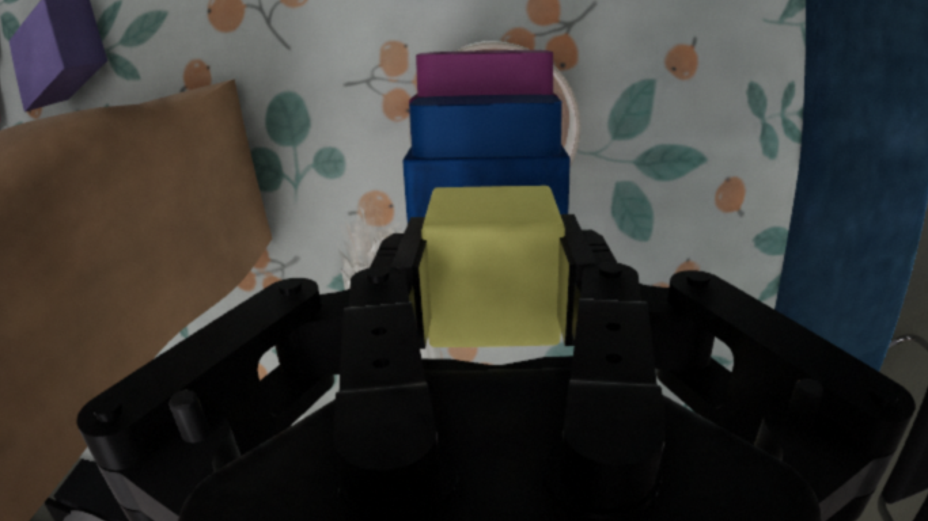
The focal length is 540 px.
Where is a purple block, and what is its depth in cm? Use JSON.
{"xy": [45, 65], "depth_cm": 26.2}
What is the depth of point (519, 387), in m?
0.08
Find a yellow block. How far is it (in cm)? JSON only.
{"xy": [491, 293], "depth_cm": 14.0}
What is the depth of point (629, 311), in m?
0.09
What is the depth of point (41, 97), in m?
0.27
